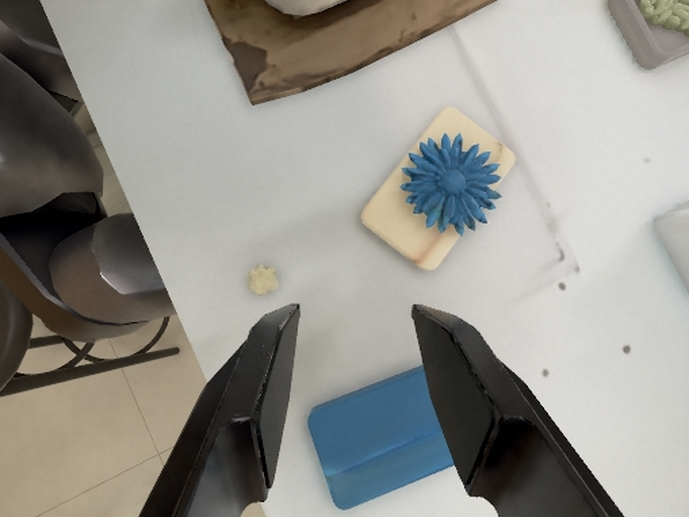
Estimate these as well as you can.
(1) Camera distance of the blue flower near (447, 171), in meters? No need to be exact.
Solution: That's 0.15 meters.
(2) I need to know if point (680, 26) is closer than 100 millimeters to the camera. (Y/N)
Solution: N
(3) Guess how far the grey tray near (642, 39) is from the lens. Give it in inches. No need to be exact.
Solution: Close to 7 inches.
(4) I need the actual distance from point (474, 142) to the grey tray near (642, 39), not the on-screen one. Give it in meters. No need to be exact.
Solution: Close to 0.13 meters.
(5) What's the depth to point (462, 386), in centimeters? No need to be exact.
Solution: 6 centimeters or so.
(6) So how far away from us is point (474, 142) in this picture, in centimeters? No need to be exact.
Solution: The depth is 16 centimeters.
